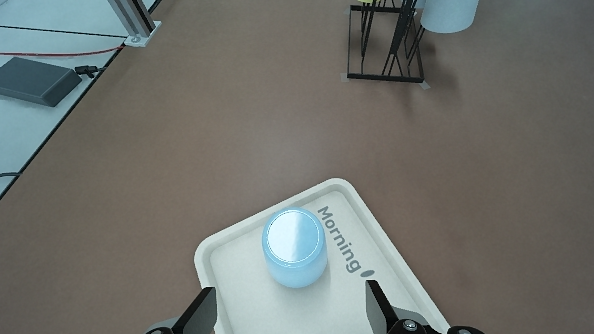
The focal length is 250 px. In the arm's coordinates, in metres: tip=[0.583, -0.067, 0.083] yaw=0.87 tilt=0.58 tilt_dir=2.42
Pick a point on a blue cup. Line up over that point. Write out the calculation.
Blue cup: at (294, 246)
Spot straight below the gripper: (298, 298)
Error right in the image ≈ -0.002 m
Error up in the image ≈ 0.038 m
Image right, in the arm's axes = (cos(yaw), sin(yaw)) = (cos(0.87), sin(0.87)) = (0.645, 0.764)
Image up, in the arm's axes = (-sin(yaw), cos(yaw)) = (-0.764, 0.645)
Move = error right × image right + error up × image up = -0.002 × (0.645, 0.764) + 0.038 × (-0.764, 0.645) = (-0.030, 0.023) m
Goal = tip + move = (0.583, -0.067) + (-0.030, 0.023) = (0.553, -0.044) m
Distance to move = √((-0.030)² + 0.023²) = 0.038 m
Lined up already (within 0.02 m)? 0.038 ≥ 0.02, so no
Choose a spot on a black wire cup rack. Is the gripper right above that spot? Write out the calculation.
Black wire cup rack: at (402, 31)
Spot straight below the gripper: (298, 298)
Error right in the image ≈ 0.161 m
Error up in the image ≈ 0.352 m
Image right, in the arm's axes = (cos(yaw), sin(yaw)) = (cos(0.87), sin(0.87)) = (0.645, 0.764)
Image up, in the arm's axes = (-sin(yaw), cos(yaw)) = (-0.764, 0.645)
Move = error right × image right + error up × image up = 0.161 × (0.645, 0.764) + 0.352 × (-0.764, 0.645) = (-0.165, 0.350) m
Goal = tip + move = (0.583, -0.067) + (-0.165, 0.350) = (0.418, 0.283) m
Distance to move = √((-0.165)² + 0.350²) = 0.387 m
Lined up (within 0.02 m)? 0.387 ≥ 0.02, so no
